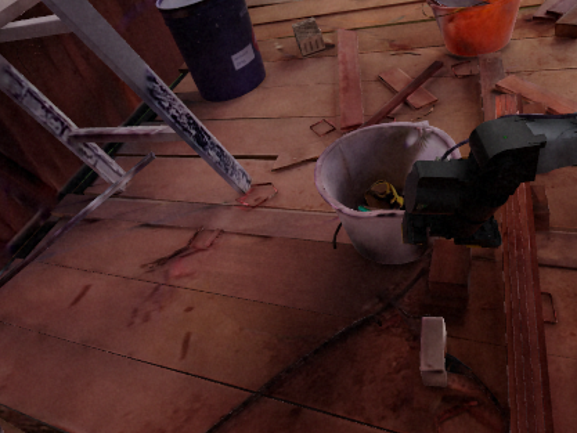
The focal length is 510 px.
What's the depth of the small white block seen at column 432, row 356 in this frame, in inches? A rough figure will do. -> 35 in
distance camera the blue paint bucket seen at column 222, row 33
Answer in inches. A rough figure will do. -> 66 in
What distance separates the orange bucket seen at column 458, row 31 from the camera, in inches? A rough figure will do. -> 61 in
